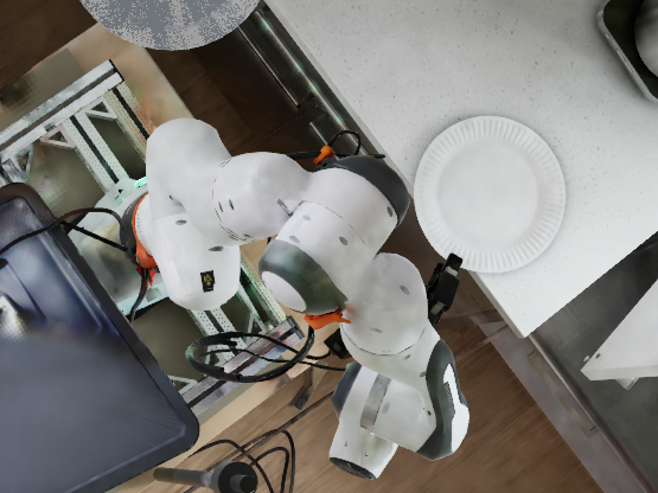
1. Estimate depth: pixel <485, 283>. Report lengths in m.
3.73 m
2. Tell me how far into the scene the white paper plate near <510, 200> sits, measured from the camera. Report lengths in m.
3.74 m
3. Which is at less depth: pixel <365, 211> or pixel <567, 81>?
Pixel <365, 211>
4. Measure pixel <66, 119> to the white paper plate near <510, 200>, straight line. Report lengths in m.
0.65 m
